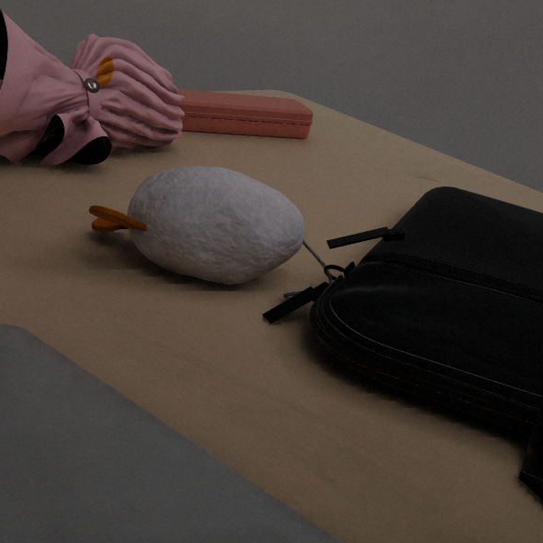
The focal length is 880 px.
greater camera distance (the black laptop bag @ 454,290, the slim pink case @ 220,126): the slim pink case
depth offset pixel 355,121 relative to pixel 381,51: -0.276 m
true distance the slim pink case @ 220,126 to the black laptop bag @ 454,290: 0.357 m
